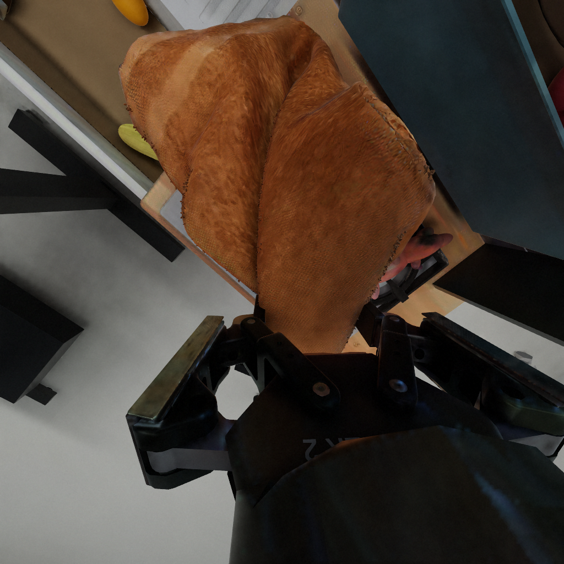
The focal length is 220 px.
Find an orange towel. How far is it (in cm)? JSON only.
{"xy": [308, 193], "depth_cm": 10.2}
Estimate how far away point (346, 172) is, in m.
0.09
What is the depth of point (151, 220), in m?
0.79
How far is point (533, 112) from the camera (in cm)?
10.7
